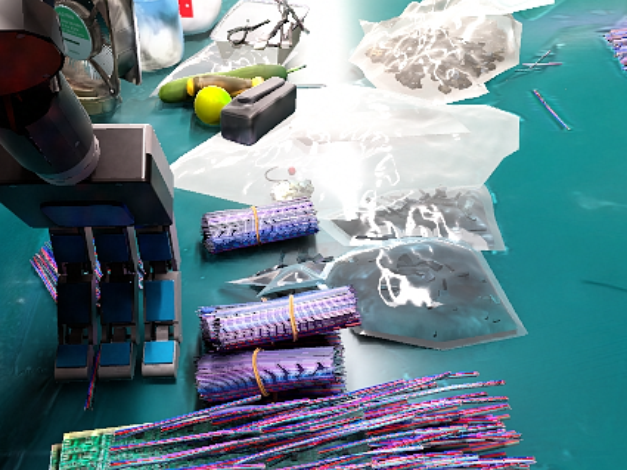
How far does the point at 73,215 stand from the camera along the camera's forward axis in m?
0.614

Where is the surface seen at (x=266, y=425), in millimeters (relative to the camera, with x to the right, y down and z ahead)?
(-30, 122, 591)

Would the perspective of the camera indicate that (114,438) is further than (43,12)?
Yes

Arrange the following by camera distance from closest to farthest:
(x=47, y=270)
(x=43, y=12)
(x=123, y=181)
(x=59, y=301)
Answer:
(x=43, y=12), (x=123, y=181), (x=59, y=301), (x=47, y=270)

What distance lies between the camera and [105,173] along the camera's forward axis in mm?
554

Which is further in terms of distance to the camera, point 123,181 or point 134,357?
point 134,357

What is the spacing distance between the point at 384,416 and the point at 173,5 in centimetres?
67.4

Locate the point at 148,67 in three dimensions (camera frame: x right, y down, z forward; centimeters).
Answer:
(-20.0, -20.4, 111.9)

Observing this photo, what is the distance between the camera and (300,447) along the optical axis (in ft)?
1.883

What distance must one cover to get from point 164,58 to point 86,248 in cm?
47.6

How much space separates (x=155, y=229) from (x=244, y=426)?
17.6cm

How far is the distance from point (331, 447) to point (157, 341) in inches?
7.82

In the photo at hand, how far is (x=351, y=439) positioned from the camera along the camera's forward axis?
58.4 centimetres

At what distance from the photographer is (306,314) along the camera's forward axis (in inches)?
25.32

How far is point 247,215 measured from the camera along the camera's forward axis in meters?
0.824

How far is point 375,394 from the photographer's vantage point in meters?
0.617

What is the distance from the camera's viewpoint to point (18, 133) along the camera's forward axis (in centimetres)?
45.2
